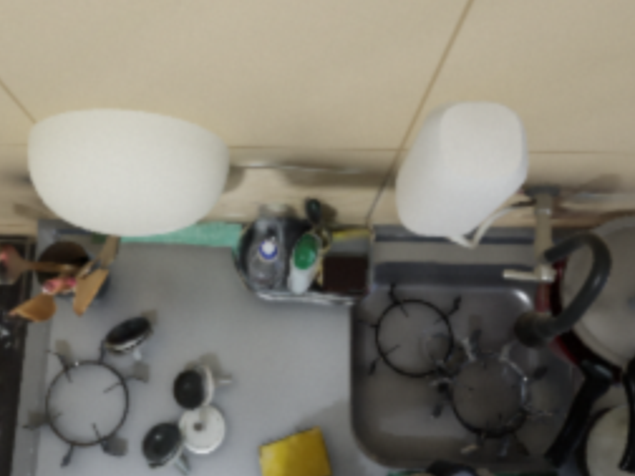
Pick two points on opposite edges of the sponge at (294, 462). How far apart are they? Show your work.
Actual size ≈ 11.8 cm
Opposite edges: (262, 473), (327, 452)
Apparent size = sqrt((327 - 262)^2 + (473 - 452)^2) = 68 px
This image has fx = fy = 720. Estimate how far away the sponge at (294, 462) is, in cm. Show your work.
Depth = focal length * actual size / apparent size = 720 * 11.8 / 68 = 124.9 cm
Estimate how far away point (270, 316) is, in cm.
133.3
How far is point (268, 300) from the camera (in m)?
1.34
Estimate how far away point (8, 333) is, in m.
1.50
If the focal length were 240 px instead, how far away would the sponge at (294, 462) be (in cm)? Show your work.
Depth = focal length * actual size / apparent size = 240 * 11.8 / 68 = 41.6 cm
